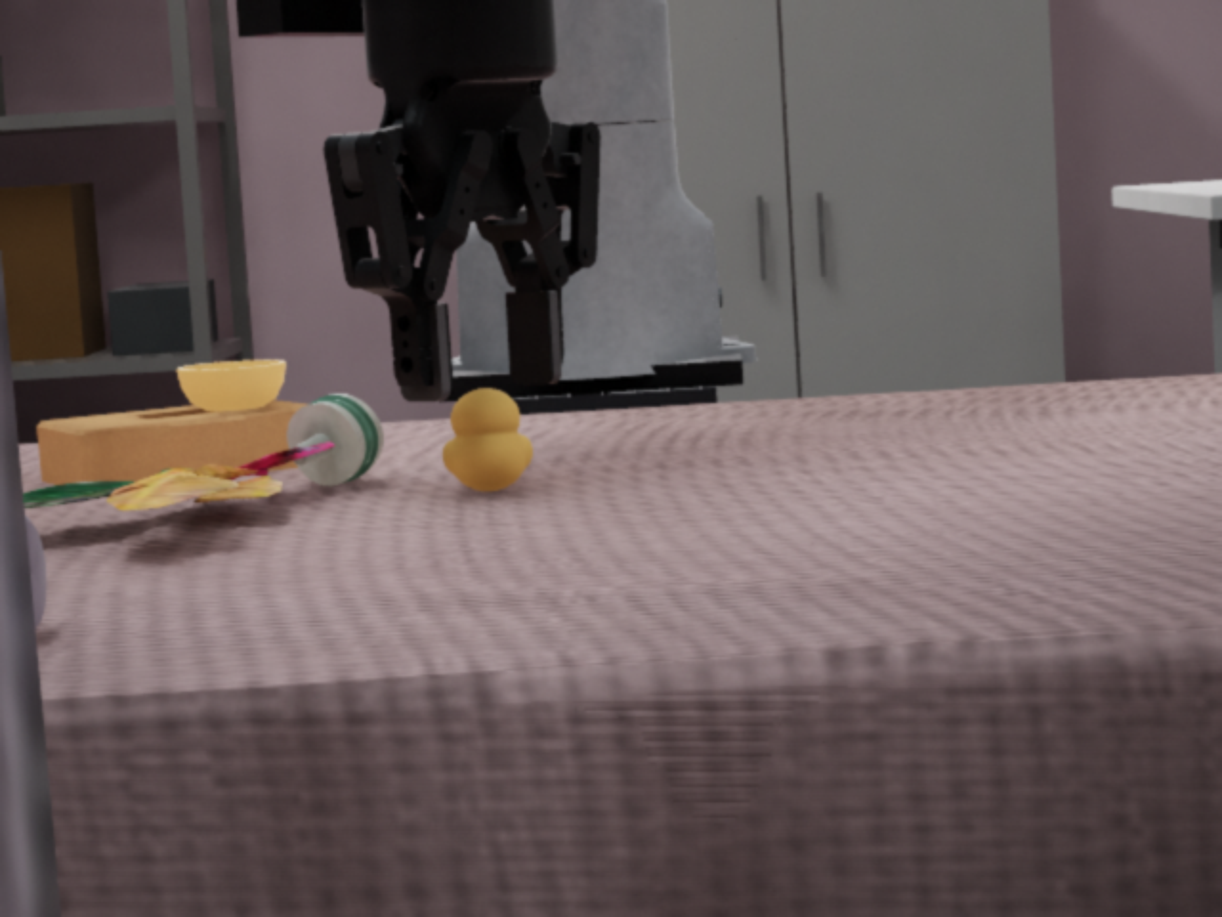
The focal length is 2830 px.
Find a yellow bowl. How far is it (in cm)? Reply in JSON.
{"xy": [245, 384], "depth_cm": 126.0}
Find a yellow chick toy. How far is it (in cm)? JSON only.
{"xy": [476, 425], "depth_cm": 111.1}
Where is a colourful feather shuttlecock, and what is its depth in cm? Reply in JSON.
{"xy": [346, 438], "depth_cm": 116.4}
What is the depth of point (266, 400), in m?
1.27
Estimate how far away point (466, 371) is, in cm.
161.0
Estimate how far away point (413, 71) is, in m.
1.08
